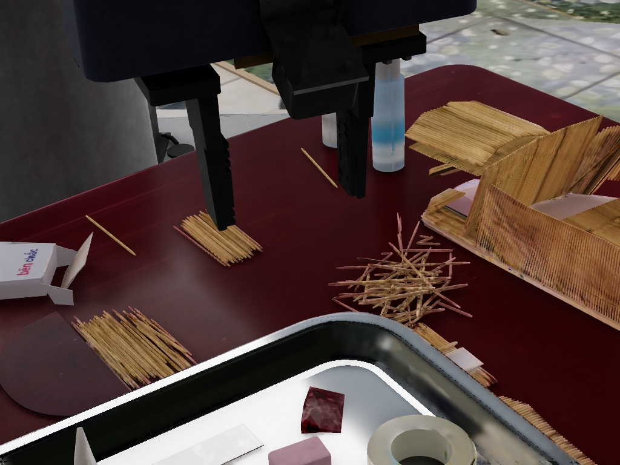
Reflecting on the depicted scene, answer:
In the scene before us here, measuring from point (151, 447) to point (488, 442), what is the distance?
0.158 metres

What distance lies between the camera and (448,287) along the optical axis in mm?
657

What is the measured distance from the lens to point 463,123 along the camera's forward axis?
70.0 cm

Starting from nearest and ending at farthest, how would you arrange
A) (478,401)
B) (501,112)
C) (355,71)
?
1. (355,71)
2. (478,401)
3. (501,112)

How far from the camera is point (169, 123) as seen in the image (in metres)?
1.250

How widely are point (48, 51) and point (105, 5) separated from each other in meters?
0.496

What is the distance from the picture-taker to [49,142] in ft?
2.939

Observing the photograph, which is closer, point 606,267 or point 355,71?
point 355,71

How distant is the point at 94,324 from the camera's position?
25.42 inches

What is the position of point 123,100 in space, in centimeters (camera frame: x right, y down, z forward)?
(-14.6, -10.4, 92.6)

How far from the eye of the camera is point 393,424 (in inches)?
21.13

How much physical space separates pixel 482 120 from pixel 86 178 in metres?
0.358

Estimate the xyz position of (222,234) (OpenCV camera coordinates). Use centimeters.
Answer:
(-5.3, 0.1, 72.1)

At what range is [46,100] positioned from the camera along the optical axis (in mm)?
880

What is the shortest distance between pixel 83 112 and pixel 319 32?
0.522m

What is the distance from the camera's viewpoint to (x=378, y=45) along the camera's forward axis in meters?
0.438

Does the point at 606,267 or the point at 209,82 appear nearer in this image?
the point at 209,82
